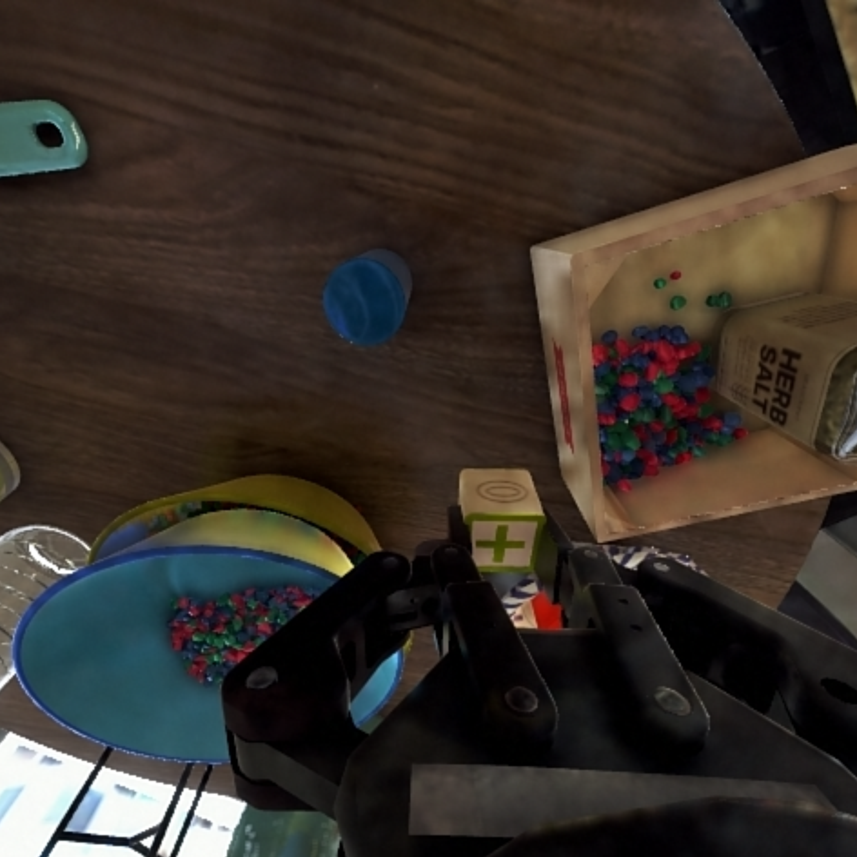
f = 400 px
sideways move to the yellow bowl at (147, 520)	7in left
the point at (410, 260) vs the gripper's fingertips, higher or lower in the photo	higher
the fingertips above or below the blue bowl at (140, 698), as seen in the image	above
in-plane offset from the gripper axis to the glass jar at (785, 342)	4in right, then 3in up
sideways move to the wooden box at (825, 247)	6in right
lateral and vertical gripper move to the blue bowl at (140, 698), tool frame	8in left, then 5in down
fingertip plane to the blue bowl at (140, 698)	1in
